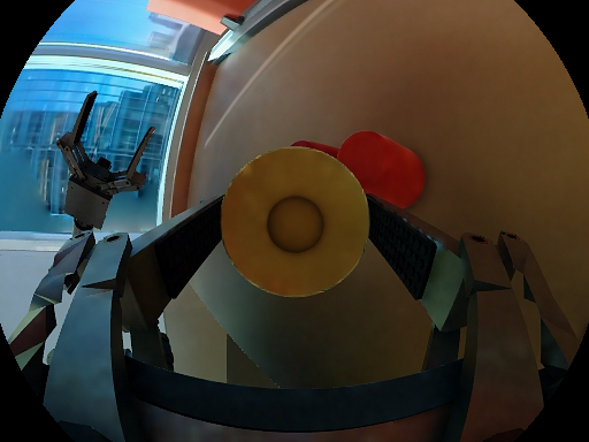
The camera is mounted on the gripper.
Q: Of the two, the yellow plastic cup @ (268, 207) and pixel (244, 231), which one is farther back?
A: yellow plastic cup @ (268, 207)
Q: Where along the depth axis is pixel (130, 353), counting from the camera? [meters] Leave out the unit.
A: 0.346
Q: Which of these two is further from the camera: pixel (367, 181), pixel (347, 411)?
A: pixel (367, 181)
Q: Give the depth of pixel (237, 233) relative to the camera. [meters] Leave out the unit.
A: 0.124
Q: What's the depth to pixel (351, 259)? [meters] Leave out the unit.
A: 0.110
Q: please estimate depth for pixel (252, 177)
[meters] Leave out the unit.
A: 0.120
